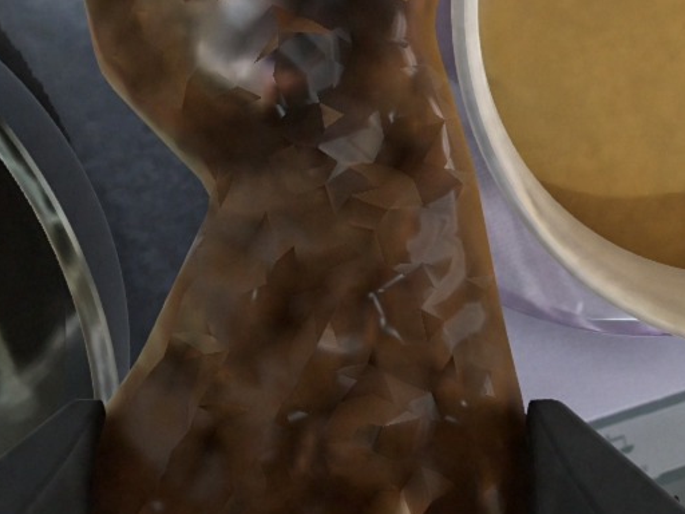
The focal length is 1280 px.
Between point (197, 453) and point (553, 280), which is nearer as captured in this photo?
point (197, 453)

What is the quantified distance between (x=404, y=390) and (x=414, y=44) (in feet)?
0.101

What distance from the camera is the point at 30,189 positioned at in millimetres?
200

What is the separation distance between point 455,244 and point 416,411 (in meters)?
0.015

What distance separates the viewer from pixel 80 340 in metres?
0.280

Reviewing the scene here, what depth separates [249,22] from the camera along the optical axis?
110 millimetres

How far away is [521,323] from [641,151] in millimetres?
62

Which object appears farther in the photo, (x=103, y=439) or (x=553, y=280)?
(x=553, y=280)

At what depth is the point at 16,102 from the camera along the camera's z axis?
0.766 feet

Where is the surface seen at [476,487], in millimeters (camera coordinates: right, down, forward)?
(12, 21, 114)

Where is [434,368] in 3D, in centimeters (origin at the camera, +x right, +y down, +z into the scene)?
(0.8, 1.0, 11.3)

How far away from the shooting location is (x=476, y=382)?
4.41 inches

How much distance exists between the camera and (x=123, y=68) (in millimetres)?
115

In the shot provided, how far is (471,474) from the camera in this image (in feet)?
0.373

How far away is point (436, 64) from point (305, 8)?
0.048ft

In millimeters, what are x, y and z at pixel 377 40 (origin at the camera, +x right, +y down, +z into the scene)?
(3, -19, 111)

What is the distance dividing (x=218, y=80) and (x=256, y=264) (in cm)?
1.6

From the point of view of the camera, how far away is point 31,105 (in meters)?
0.245

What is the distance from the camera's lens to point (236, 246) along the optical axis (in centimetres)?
11.4

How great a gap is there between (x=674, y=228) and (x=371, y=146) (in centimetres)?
11.2
